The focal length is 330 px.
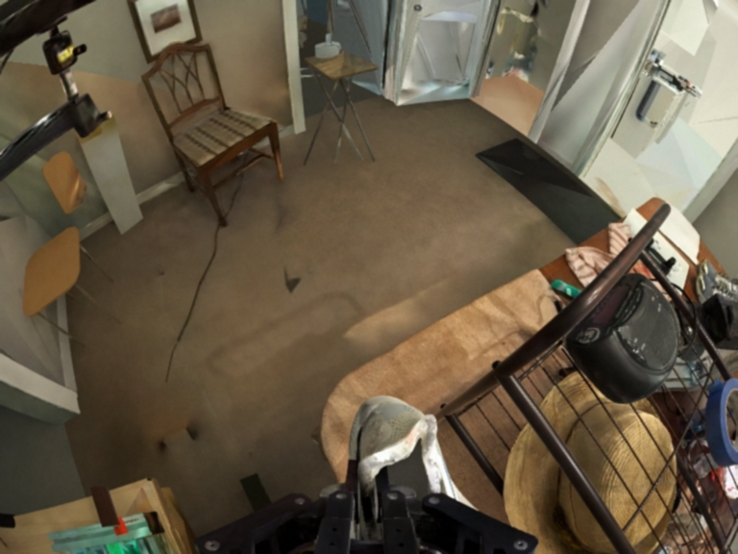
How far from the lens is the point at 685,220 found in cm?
85.5

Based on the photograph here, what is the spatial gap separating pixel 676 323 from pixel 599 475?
18.1cm

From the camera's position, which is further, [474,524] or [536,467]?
[536,467]

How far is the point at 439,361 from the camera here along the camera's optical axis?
0.573m

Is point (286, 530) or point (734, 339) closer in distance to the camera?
point (286, 530)

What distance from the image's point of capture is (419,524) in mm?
119

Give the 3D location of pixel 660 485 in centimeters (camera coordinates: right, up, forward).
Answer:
(34.6, -24.7, 21.9)

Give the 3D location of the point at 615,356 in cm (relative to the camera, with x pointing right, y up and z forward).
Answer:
(20.0, -6.4, 20.7)

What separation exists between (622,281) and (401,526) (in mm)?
319

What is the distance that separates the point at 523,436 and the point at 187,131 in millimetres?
1901

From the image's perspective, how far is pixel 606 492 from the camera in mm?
229

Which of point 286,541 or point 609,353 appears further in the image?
point 609,353

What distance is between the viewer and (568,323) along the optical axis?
178mm

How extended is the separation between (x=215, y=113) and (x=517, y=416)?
1.952 m

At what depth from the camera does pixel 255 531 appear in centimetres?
9.5

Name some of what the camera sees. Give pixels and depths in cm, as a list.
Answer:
- dark brown wire rack [534,419]: 21.8 cm
- wooden chair [203,153]: 133.1 cm

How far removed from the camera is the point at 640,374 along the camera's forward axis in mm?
196

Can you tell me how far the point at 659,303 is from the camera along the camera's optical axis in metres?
0.228
